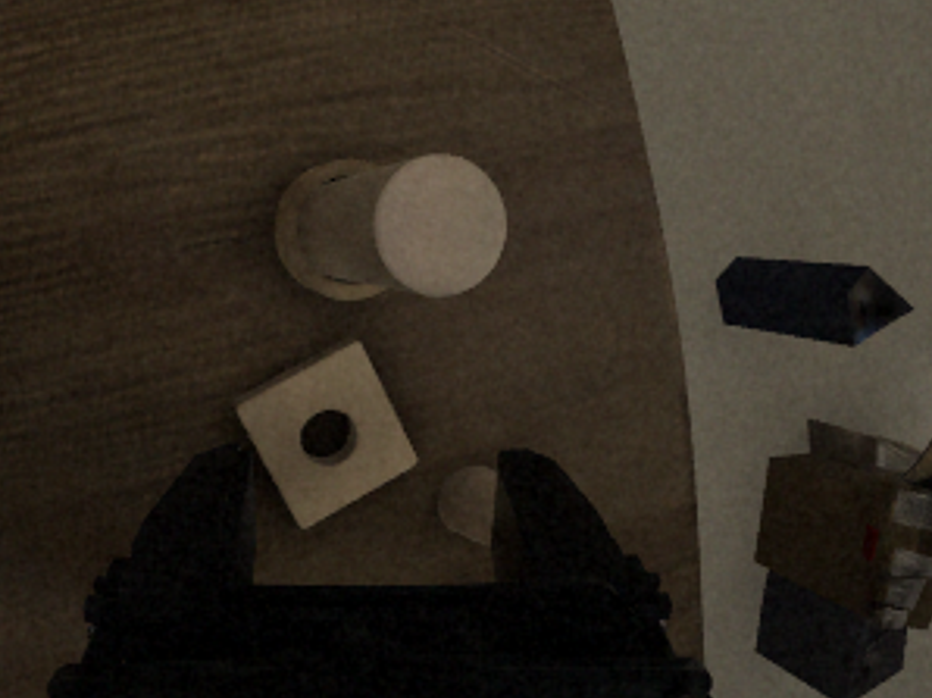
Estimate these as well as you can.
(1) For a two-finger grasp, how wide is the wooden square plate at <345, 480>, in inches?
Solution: 1.7 in.
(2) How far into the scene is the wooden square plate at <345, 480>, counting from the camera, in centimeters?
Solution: 24.9 cm.
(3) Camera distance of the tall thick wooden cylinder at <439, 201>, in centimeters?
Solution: 16.7 cm.
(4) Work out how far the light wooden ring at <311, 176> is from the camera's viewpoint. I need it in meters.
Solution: 0.236 m.
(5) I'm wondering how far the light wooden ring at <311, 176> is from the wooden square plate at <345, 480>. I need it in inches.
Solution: 3.7 in.
